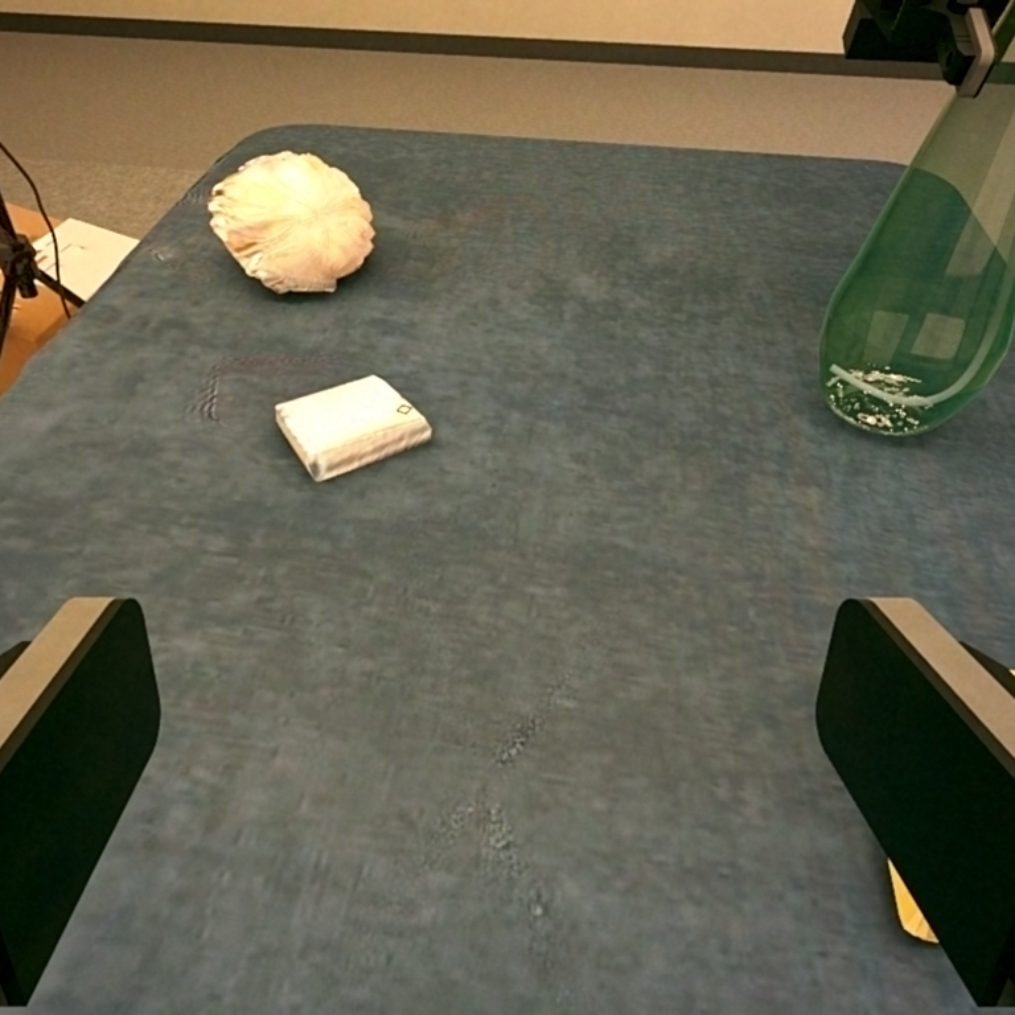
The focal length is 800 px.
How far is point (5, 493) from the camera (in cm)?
45.0
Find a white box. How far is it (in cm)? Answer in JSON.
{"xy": [335, 432], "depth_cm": 45.7}
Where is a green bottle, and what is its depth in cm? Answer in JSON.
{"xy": [882, 333], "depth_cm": 43.2}
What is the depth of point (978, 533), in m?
0.430
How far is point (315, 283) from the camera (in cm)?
58.7
